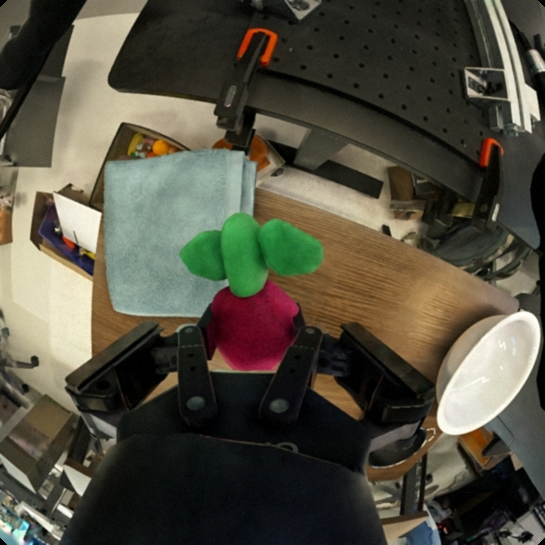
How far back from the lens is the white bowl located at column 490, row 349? It's about 31.1 centimetres away.
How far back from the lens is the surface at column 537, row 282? It's about 61.7 centimetres away.
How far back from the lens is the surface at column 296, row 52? It's about 17.9 centimetres away.
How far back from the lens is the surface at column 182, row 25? It's about 17.5 centimetres away.
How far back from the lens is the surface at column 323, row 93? It's about 20.1 centimetres away.
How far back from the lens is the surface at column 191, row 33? It's about 17.9 centimetres away.
